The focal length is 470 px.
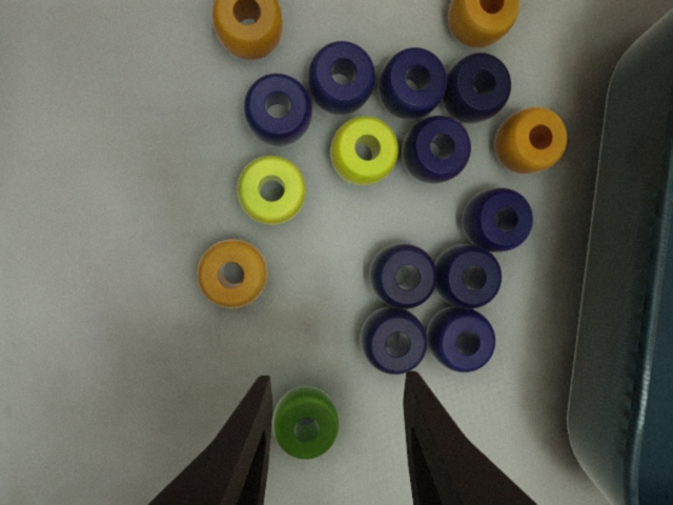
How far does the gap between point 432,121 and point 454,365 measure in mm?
104

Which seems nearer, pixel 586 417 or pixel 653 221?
pixel 653 221

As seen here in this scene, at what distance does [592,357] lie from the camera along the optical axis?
0.199m

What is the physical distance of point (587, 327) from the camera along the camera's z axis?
207 millimetres

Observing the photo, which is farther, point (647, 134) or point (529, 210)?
point (529, 210)

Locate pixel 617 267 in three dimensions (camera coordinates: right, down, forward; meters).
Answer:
(0.112, 0.006, 0.187)

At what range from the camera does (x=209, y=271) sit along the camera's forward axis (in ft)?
0.617

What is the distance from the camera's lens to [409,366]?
0.651 ft

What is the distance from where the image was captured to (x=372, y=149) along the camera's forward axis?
0.208 meters

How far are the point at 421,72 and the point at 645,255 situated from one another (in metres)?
0.113

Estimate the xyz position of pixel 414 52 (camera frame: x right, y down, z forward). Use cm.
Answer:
(3.2, -8.3, 19.5)

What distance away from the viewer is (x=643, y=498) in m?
0.217

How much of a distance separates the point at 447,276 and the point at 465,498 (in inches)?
4.85

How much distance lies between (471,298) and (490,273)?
1.4cm

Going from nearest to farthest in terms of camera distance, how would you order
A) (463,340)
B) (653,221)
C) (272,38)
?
1. (653,221)
2. (272,38)
3. (463,340)

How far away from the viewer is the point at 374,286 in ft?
0.656

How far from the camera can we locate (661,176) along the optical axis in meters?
0.162
